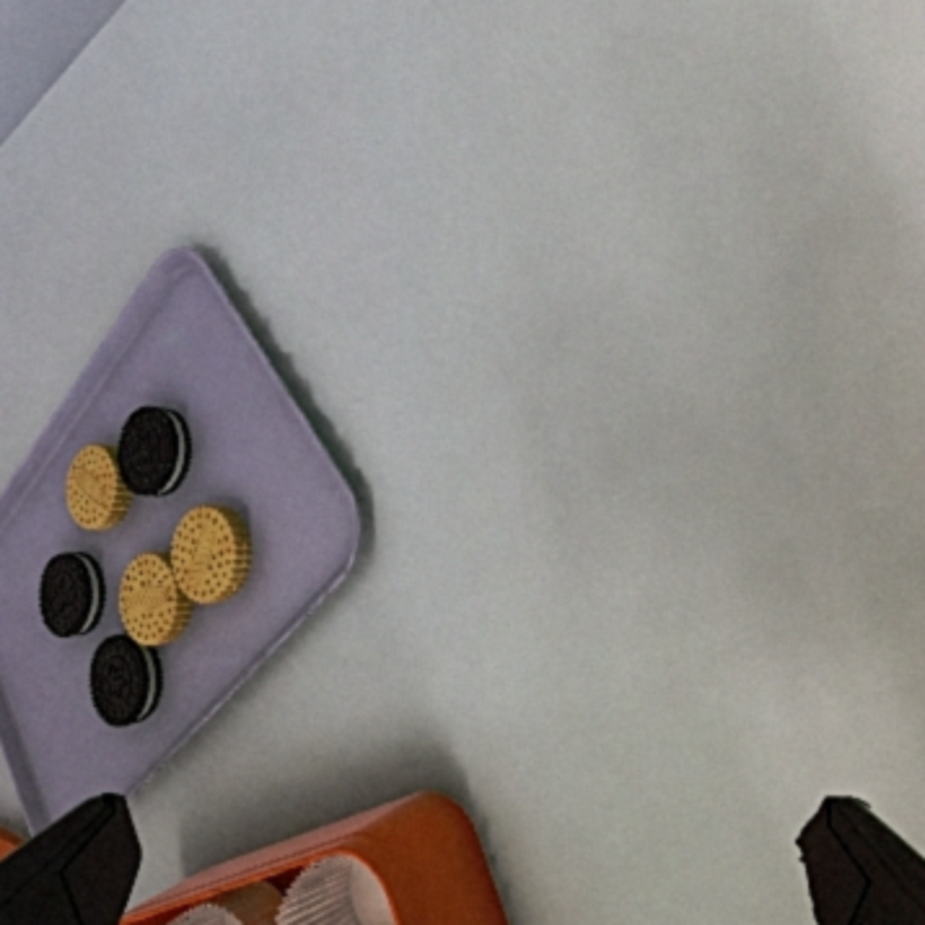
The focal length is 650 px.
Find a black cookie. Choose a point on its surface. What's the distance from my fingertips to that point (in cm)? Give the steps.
Where the fingertips would meet: at (480, 830), depth ~ 9.4 cm
Black cookie: at (120, 677), depth ~ 34.9 cm
Ahead = object depth - fingertip depth = 34.9 - 9.4 = 25.5 cm
Right of the fingertips ~ -21.6 cm
Down from the fingertips ~ 5.5 cm
Total distance = sqrt(ahead**2 + right**2 + down**2) = sqrt(25.5**2 + (-21.6)**2 + 5.5**2) = 33.9 cm
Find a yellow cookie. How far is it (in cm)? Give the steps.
Position in the image: (213, 545)
Opposite edges: (212, 505), (212, 603)
Size in pixels = 603 - 505 = 98 px
Physical size ~ 4.8 cm
Distance = focal length * physical size / size in pixels = 650 * 4.8 / 98 = 31.8 cm
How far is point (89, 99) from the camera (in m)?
0.419
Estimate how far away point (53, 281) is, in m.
0.427
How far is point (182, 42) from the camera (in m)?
0.379
